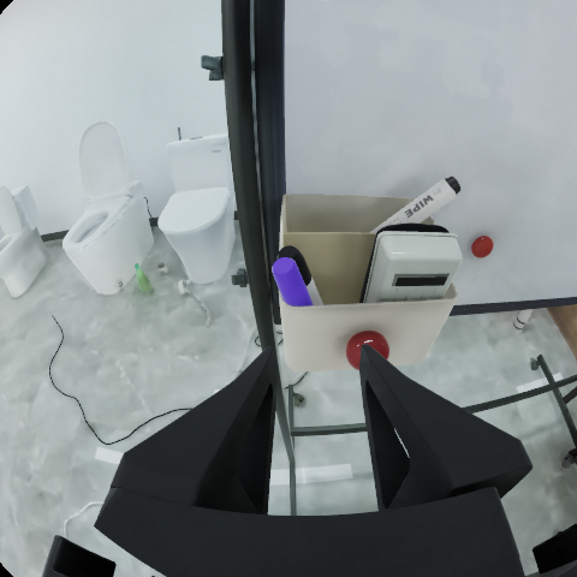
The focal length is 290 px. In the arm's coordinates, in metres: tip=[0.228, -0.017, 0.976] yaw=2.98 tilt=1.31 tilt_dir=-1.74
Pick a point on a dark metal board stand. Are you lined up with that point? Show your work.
Dark metal board stand: at (243, 66)
Spot straight below the gripper: (309, 505)
Offset right in the picture: about -0.048 m
Offset up in the picture: about 0.144 m
Picture right, in the arm's axes = (cos(yaw), sin(yaw)) = (cos(2.98), sin(2.98)) = (-0.987, 0.161)
Picture up, in the arm's axes = (-sin(yaw), cos(yaw)) = (-0.161, -0.987)
Move = offset right * picture right + offset up * picture up = -0.048 * (-0.987, 0.161) + 0.144 * (-0.161, -0.987) = (0.024, -0.150) m
Target = tip + move = (0.228, -0.017) + (0.024, -0.150) = (0.252, -0.167) m
Length of the move = sqrt(0.024^2 + (-0.150)^2) = 0.152 m
Lined up (within 0.02 m)? 0.152 >= 0.02, so no
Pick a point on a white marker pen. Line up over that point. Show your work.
White marker pen: at (448, 184)
Spot straight below the gripper: (309, 505)
Offset right in the picture: about 0.100 m
Offset up in the picture: about 0.124 m
Picture right, in the arm's axes = (cos(yaw), sin(yaw)) = (cos(2.98), sin(2.98)) = (-0.987, 0.161)
Picture up, in the arm's axes = (-sin(yaw), cos(yaw)) = (-0.161, -0.987)
Move = offset right * picture right + offset up * picture up = 0.100 * (-0.987, 0.161) + 0.124 * (-0.161, -0.987) = (-0.119, -0.106) m
Target = tip + move = (0.228, -0.017) + (-0.119, -0.106) = (0.109, -0.123) m
Length of the move = sqrt((-0.119)^2 + (-0.106)^2) = 0.159 m
Lined up before moving (within 0.02 m)? 0.159 >= 0.02, so no
